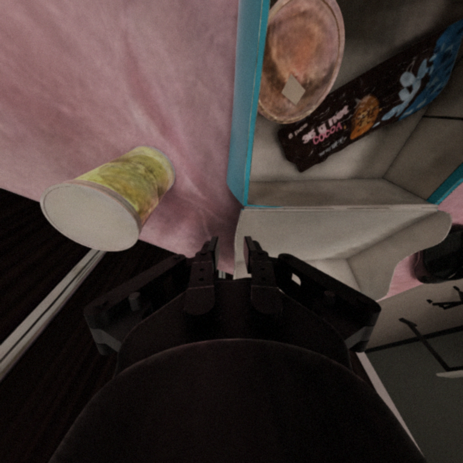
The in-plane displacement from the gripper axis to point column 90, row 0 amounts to 143 mm left and 238 mm up.
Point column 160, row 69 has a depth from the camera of 185 mm.
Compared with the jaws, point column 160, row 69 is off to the left.
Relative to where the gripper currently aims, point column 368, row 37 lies 157 mm right and 220 mm up.
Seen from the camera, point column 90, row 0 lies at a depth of 154 mm.
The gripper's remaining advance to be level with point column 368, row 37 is 91 mm.
